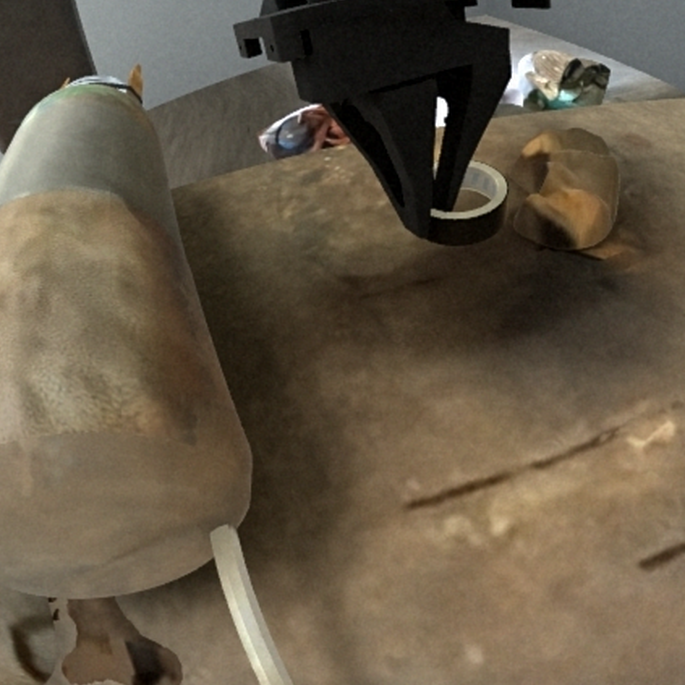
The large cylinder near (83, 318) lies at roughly 13 cm from the camera.
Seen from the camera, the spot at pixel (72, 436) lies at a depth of 10 cm.
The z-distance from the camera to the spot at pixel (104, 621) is 18 cm.
